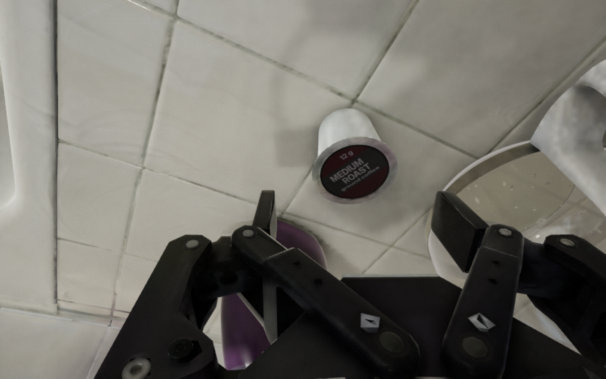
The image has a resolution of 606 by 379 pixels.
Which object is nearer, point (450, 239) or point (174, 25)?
point (450, 239)

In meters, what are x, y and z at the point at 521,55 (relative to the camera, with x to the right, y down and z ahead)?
(0.129, -0.079, 0.193)

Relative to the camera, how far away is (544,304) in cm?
11.7

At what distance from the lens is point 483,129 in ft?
0.740

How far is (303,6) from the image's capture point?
0.172 m

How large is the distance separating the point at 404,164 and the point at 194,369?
0.209 metres

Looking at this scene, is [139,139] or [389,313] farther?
[139,139]

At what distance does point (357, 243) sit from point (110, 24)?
0.244 m

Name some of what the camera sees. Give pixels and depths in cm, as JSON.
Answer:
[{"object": "white coffee pod", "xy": [344, 151], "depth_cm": 17.9}]

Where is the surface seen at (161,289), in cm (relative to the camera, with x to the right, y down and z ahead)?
(-3.9, 2.7, 9.0)

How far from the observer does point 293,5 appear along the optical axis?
172 millimetres

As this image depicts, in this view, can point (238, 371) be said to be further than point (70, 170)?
No

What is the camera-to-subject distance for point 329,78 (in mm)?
199

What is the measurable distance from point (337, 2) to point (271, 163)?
11.2 centimetres

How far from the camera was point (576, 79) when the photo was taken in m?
0.204

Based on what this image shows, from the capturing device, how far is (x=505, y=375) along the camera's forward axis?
0.068 metres

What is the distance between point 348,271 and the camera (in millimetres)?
333

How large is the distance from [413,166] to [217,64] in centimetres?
15.5
